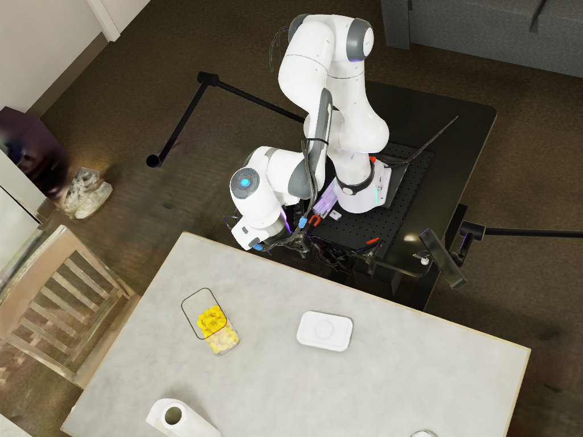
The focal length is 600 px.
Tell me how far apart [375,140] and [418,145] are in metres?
0.55

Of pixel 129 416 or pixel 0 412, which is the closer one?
pixel 129 416

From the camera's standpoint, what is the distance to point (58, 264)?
2133mm

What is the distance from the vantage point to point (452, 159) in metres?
2.12

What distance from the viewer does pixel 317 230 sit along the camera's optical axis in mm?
2035

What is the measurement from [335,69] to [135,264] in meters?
1.84

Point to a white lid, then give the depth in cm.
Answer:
[324, 328], 179.2 cm

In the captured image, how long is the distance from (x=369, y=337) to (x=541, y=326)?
1033 mm

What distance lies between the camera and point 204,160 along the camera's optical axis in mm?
3357

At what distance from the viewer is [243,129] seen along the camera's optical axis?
3.42m

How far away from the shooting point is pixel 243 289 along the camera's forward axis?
6.477ft

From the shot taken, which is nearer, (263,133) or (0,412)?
(0,412)

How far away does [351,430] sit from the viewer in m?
1.66

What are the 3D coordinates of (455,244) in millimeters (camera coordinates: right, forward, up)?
(747, 2742, -121)

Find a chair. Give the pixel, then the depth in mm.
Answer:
(44, 263), 2093 mm

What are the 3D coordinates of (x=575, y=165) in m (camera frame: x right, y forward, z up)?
(1.339, 2.835, 0.251)

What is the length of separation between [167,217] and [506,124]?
1818mm

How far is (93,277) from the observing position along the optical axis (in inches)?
121.11

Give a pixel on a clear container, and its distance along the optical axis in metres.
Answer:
(221,345), 1.811 metres

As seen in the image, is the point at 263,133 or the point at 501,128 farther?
the point at 263,133
